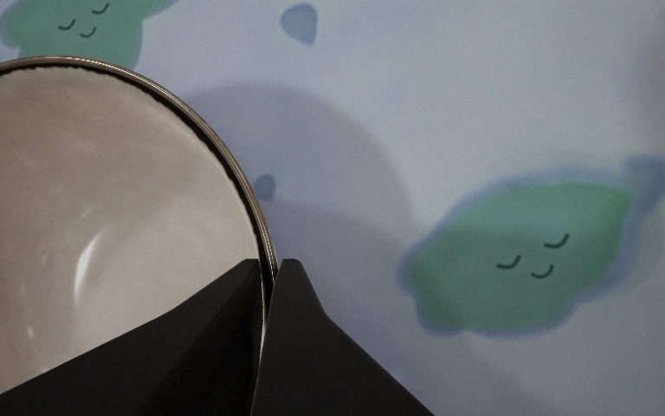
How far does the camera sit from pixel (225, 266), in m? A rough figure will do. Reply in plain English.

Looking through the camera, pixel (225, 266) is about 0.16 metres away.

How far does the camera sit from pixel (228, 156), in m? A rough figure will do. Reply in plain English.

Looking through the camera, pixel (228, 156) is about 0.11 metres away.

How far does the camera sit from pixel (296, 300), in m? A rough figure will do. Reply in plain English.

Looking through the camera, pixel (296, 300) is about 0.08 metres away.

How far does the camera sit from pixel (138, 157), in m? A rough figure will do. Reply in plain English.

Looking through the camera, pixel (138, 157) is about 0.15 metres away.

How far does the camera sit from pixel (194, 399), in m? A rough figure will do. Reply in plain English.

Looking through the camera, pixel (194, 399) is about 0.06 metres away.

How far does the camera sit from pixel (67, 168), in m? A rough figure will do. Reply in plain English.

Looking through the camera, pixel (67, 168) is about 0.16 metres away.

